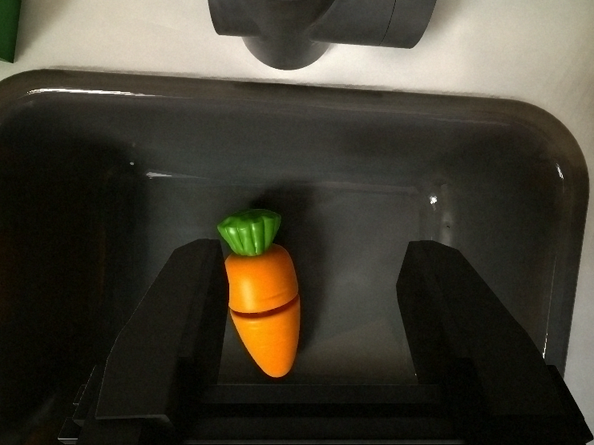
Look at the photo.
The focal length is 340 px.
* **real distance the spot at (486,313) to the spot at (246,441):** 0.06 meters
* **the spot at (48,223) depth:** 0.16 meters
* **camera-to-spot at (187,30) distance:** 0.13 meters
